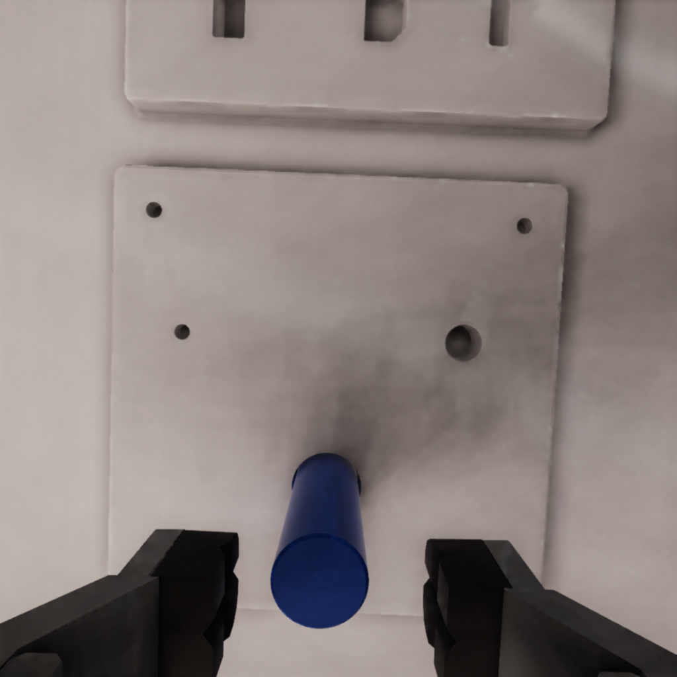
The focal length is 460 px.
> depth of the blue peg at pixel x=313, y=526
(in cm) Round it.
~8 centimeters.
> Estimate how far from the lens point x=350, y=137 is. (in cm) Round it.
~12 centimeters.
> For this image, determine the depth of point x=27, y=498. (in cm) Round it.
~12 centimeters.
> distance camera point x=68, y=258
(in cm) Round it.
~12 centimeters.
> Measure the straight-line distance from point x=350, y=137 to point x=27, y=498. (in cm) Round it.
~13 centimeters.
